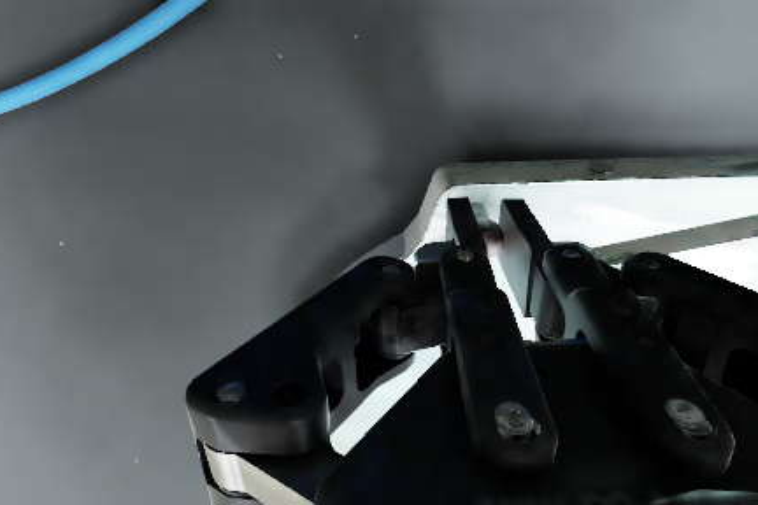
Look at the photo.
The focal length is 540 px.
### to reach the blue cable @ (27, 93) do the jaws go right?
Nope

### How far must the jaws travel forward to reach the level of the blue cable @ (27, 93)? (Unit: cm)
3.3cm

